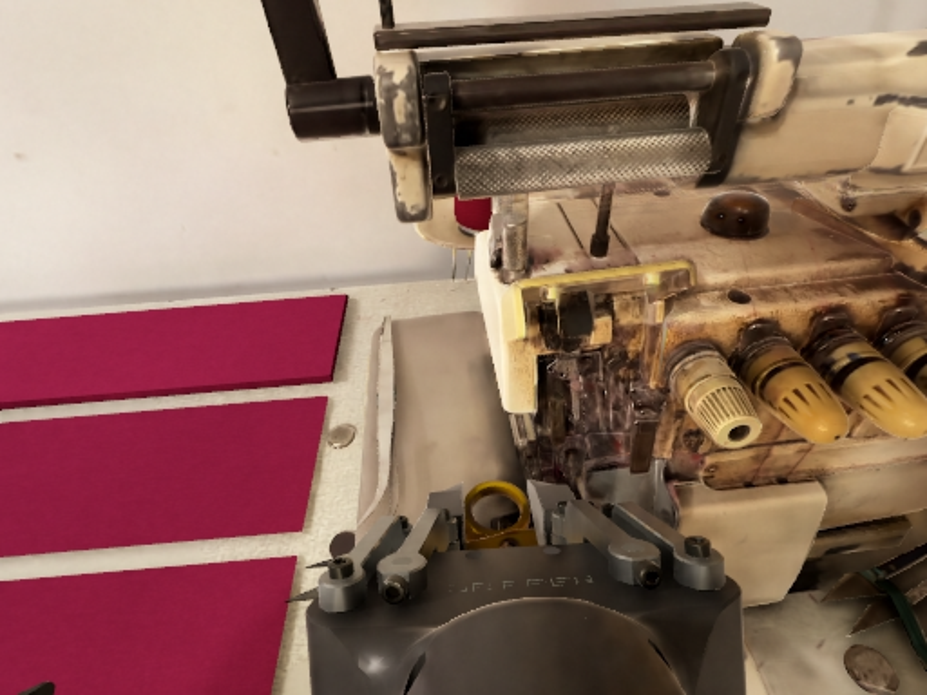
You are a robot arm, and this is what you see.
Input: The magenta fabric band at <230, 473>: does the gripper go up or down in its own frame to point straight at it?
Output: down
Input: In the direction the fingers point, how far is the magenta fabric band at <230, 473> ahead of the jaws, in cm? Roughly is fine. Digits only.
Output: 13
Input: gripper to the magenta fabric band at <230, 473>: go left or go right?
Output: left
